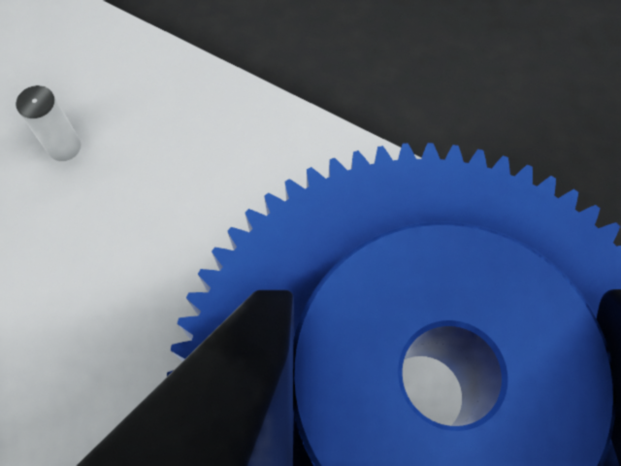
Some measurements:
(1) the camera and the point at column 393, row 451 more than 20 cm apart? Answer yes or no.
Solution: No.
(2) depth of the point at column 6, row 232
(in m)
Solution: 0.151
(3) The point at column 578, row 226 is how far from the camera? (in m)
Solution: 0.089
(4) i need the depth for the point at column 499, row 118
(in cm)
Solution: 17.2
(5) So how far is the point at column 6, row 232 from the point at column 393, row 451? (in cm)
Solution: 11.2
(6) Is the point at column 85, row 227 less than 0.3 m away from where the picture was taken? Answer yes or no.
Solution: Yes.
